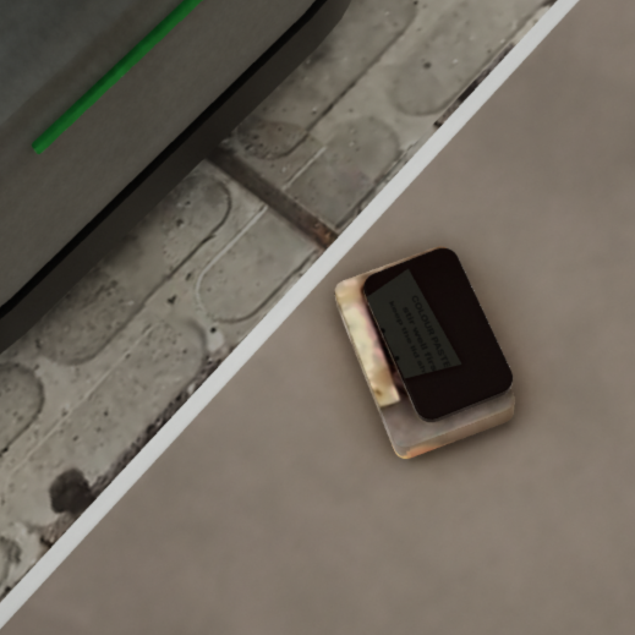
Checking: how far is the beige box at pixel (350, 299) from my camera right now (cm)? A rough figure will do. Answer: Approx. 98 centimetres
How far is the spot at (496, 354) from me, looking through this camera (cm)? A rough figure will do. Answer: Approx. 95 centimetres
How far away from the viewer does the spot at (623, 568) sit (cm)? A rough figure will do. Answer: Approx. 93 centimetres
